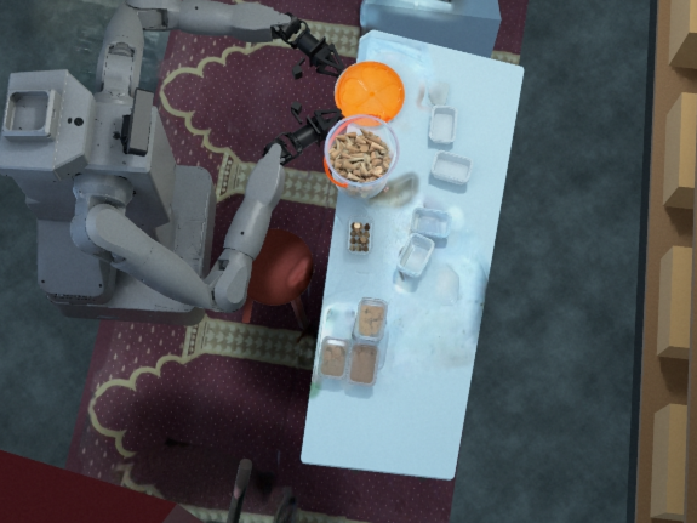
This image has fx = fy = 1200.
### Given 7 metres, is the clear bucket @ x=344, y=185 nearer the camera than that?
Yes.

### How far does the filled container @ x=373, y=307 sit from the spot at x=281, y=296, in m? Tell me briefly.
That's roughly 0.55 metres.

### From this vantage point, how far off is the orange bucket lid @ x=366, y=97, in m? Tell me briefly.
Approximately 3.51 metres.

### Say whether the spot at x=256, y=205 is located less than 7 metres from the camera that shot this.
Yes.

